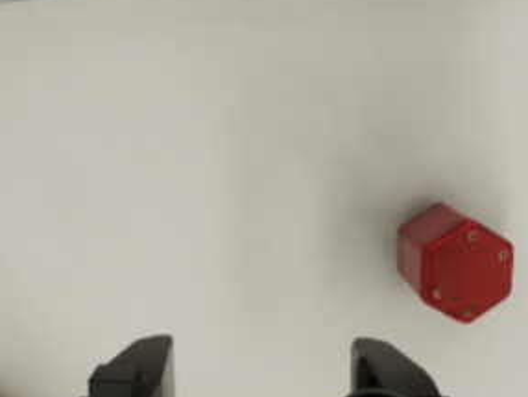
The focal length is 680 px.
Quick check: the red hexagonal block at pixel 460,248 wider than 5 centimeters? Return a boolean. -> False
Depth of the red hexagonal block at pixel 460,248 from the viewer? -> Around 253 millimeters.
